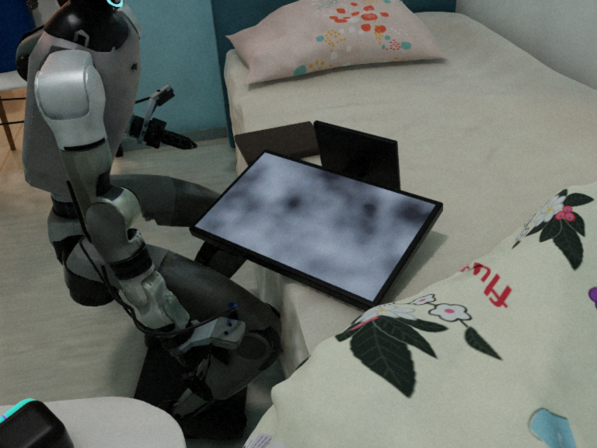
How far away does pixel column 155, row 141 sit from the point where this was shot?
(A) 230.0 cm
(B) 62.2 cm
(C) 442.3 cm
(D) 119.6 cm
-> (D)
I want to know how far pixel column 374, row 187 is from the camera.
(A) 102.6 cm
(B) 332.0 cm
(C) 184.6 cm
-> (A)
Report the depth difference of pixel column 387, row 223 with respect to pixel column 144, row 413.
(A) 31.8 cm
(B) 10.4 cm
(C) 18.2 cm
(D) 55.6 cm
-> (C)
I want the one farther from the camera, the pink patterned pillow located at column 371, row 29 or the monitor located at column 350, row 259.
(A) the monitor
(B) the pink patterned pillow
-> (B)
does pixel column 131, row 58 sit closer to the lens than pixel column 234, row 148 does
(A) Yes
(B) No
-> (A)
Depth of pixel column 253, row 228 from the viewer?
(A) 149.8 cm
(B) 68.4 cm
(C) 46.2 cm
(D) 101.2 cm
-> (D)
